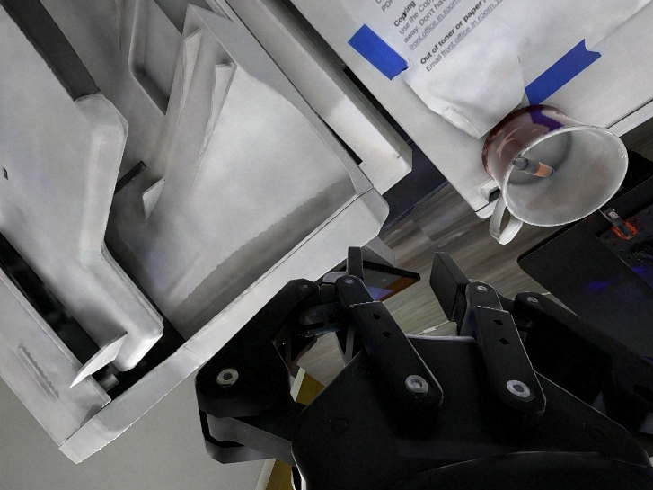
[request] Which is closer, the writing instrument or the red mug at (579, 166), to the gripper fingertips? Use a full sentence.
[reply] Of the writing instrument and the red mug, the one with less distance to the fingertips is the writing instrument.
[request] Need the left-right offset of the point at (24, 61) wrt the fingertips. Use a full sentence.
[reply] Lining my fingers up with the point at (24, 61) takes a sideways move of 19.5 centimetres to the left.
[request] hmm, the point at (454, 164)... left of my hand or right? Use a full sentence.
[reply] In the photo, the point at (454, 164) is found to the right of the gripper.
[request] Using the camera on my hand, how far up or down is the point at (373, 84) from where I point? Use a full sentence.
[reply] Seen from the wrist camera, the point at (373, 84) sits off the gripper axis vertically, at 11.6 centimetres up.
[request] In the tool frame, what's the up-or-down component of the offset to the point at (24, 61) from the tool axis? Use a full sentence.
[reply] In the wrist camera image, the vertical offset of the point at (24, 61) from the gripper's pointing line is 10.6 centimetres up.
[request] How far away along the pointing direction is the point at (24, 61) from the gripper fingertips? Use a full sentence.
[reply] Projected onto the approach axis, the distance from the fingertips to the point at (24, 61) comes to 1.7 centimetres.
[request] How far ahead of your fingertips is the point at (373, 84), counting only the way the gripper faces? Use a full sentence.
[reply] For the fingertips to be even with the point at (373, 84), the arm must advance 20.6 centimetres.
